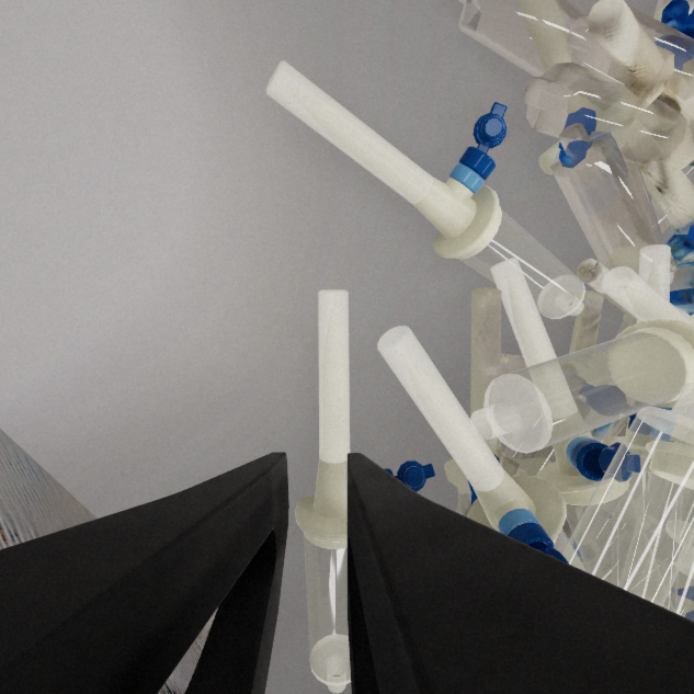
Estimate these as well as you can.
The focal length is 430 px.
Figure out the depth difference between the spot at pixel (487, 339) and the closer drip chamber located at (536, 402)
33 millimeters
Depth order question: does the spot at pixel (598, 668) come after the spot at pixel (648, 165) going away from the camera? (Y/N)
N
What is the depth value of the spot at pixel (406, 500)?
44 millimeters
